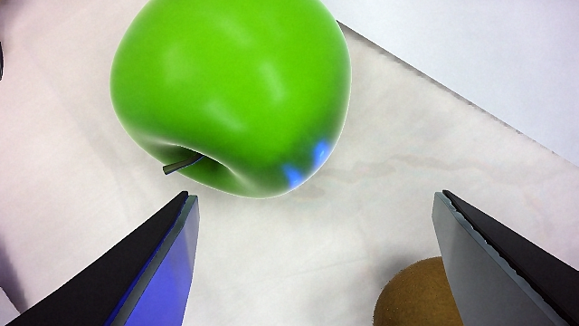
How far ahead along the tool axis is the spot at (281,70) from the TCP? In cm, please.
2.6 centimetres.
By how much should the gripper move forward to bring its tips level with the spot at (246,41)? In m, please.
0.029 metres.
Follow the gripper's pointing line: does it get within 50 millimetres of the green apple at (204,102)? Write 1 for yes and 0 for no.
1
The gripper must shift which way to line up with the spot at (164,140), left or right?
Left.
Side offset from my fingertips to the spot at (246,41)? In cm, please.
1.6 centimetres to the left.
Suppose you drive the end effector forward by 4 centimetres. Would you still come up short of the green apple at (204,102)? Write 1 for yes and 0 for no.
0
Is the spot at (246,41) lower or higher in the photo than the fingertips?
Higher.
